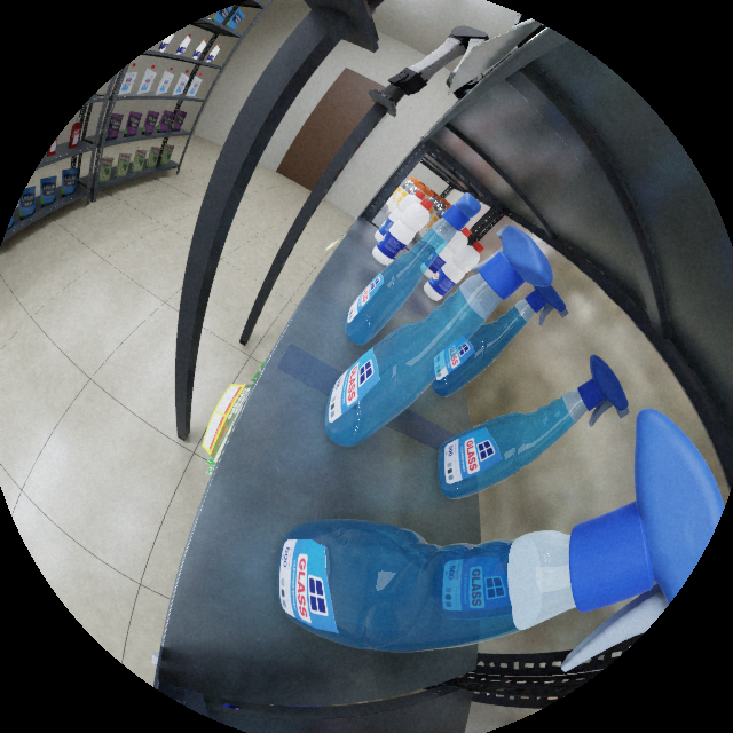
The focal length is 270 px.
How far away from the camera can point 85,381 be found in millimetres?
674

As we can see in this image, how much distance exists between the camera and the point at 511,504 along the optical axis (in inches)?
24.18

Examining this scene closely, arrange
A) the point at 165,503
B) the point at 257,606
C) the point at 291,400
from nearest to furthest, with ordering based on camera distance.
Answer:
the point at 257,606 < the point at 291,400 < the point at 165,503

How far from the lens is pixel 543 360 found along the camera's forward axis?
2.552 feet

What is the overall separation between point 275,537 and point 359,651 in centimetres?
14.9

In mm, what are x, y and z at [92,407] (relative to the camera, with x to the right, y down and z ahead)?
(-1121, 166, 659)

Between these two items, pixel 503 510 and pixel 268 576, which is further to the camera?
pixel 503 510

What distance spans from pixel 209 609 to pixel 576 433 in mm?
819

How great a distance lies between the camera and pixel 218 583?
0.14 meters

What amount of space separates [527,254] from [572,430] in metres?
0.68

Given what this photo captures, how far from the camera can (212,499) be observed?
179 millimetres

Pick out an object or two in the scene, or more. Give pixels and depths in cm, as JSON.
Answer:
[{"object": "blue spray bottle", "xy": [470, 593], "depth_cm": 6.2}, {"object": "price tag", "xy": [215, 439], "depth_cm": 23.3}]

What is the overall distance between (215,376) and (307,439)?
1.08 m

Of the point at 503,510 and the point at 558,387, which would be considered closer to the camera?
the point at 503,510

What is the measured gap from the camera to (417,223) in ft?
1.92

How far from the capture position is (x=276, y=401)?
10.84 inches

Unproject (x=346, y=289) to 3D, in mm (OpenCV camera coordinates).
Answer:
(-38, -148, 493)

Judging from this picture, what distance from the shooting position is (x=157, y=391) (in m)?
0.90
